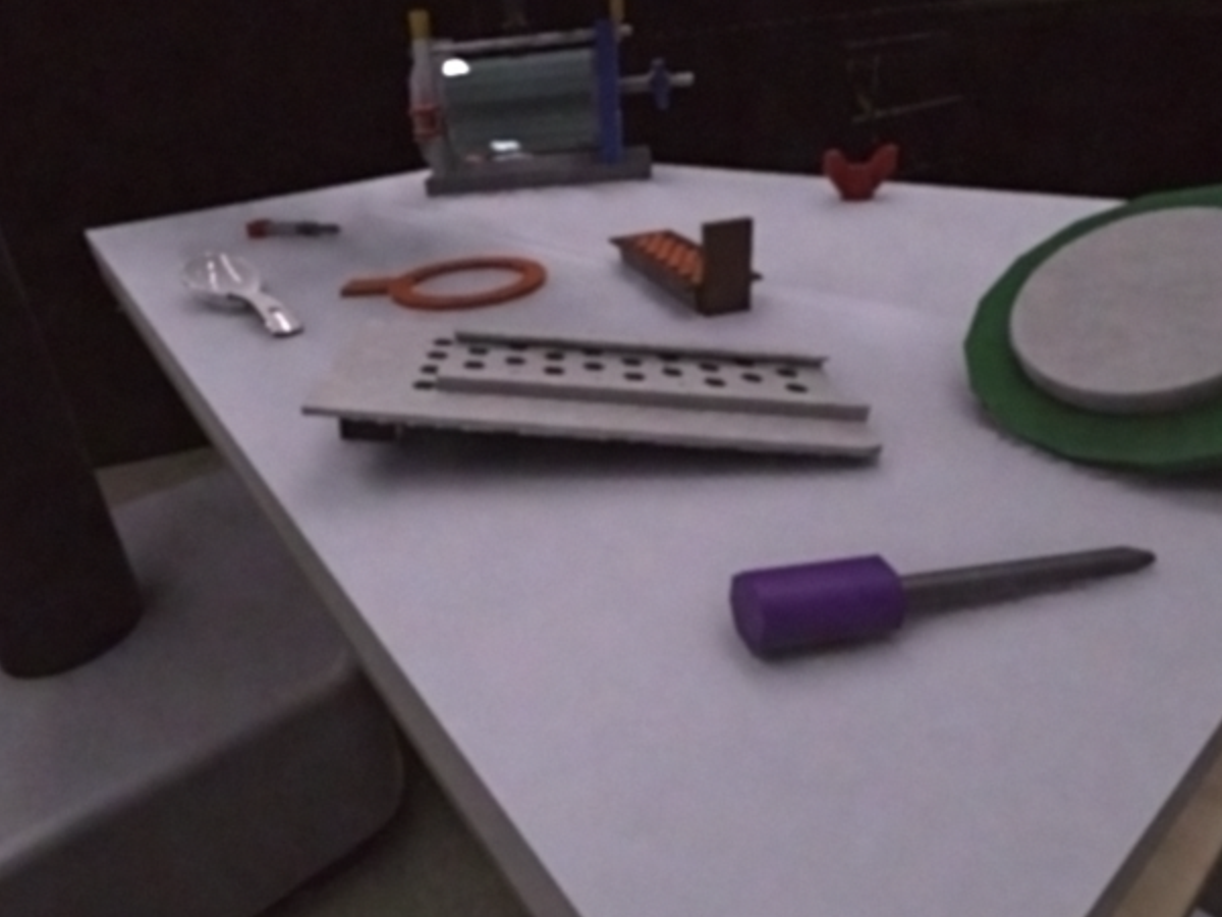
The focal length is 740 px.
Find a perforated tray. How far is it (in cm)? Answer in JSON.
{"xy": [459, 373], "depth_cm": 21.9}
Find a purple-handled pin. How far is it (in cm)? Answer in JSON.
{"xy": [825, 614], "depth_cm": 14.1}
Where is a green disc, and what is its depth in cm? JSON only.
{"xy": [1202, 339], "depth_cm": 18.2}
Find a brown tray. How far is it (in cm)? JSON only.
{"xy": [730, 280], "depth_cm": 32.5}
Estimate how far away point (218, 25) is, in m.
1.461
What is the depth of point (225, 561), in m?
0.804
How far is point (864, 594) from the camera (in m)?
0.144
